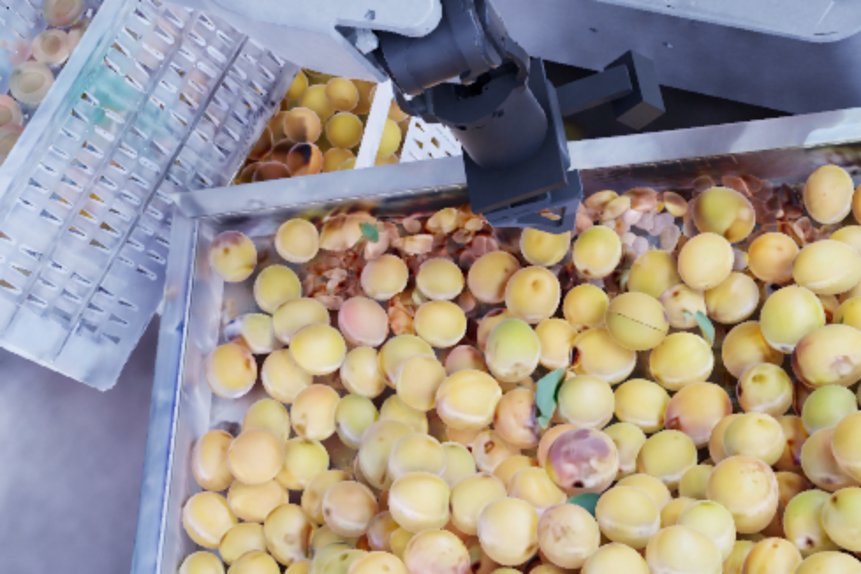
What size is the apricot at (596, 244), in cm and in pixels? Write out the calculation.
Physical span: about 3.9 cm
Endpoints: (596, 225), (596, 277)
Span in pixels = 277 - 225 = 52 px
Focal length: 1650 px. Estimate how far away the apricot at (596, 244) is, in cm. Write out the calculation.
Distance from the camera = focal length * physical span / span in pixels = 1650 * 3.9 / 52 = 123.8 cm
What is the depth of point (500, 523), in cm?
109.2
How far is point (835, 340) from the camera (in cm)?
108.8
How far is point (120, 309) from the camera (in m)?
1.558
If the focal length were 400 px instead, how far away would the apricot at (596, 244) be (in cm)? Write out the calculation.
Distance from the camera = focal length * physical span / span in pixels = 400 * 3.9 / 52 = 30.0 cm
